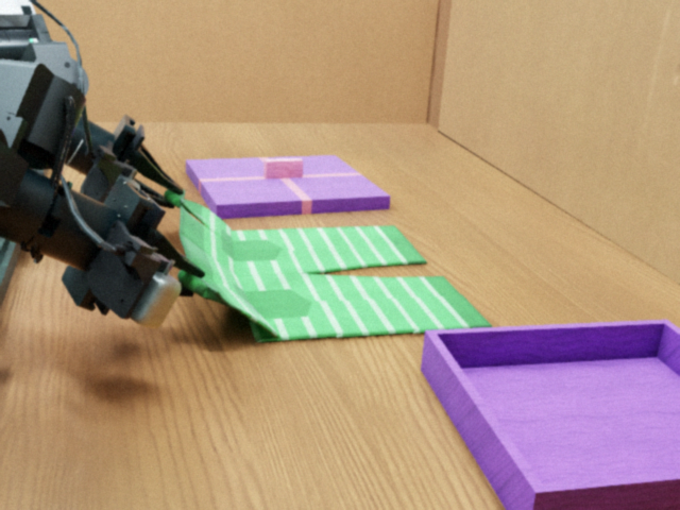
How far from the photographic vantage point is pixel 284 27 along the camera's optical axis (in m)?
1.537

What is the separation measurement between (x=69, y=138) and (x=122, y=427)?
0.224 m

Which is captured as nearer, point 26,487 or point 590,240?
point 26,487

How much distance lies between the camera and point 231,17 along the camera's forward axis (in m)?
1.505

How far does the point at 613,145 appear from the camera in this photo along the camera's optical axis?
40.44 inches

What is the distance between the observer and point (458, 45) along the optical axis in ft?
4.934

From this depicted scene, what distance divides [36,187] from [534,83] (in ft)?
2.807

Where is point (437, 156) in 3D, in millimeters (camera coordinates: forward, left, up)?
(1419, -176, 178)

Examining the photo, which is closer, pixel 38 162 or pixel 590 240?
pixel 38 162

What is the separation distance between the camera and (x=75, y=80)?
2.602ft

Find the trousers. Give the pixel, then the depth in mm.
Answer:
(275,271), 861 mm

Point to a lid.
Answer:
(282, 184)

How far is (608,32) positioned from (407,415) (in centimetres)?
66.1

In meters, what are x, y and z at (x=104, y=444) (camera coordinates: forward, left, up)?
(0.559, 0.168, -0.135)

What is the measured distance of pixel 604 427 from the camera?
61.0 centimetres

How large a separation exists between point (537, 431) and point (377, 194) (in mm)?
557

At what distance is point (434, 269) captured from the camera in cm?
90.9

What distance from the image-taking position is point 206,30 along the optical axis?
1.502 m

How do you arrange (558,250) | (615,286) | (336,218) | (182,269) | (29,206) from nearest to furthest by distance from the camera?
1. (29,206)
2. (182,269)
3. (615,286)
4. (558,250)
5. (336,218)
